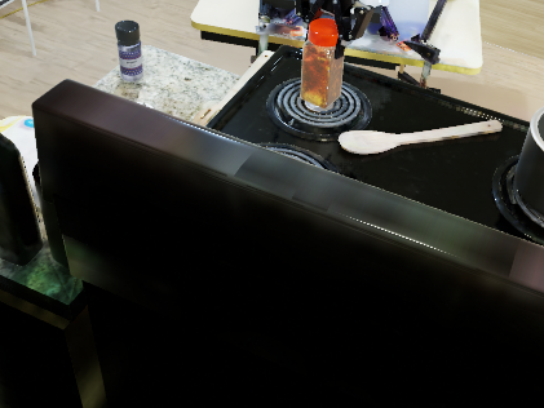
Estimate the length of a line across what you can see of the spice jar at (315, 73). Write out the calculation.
Real size ≈ 7.1 cm
Endpoints: (301, 73), (342, 75)
Apparent size = √((342 - 301)² + (75 - 73)²) = 41 px
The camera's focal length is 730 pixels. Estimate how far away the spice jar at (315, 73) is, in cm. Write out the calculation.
Distance = focal length · real size / apparent size = 730 · 7.1 / 41 = 126.4 cm
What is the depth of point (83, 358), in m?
1.099
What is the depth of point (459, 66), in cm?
160.6
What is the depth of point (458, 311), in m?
0.720
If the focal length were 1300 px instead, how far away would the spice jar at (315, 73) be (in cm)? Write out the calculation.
Distance = focal length · real size / apparent size = 1300 · 7.1 / 41 = 225.1 cm
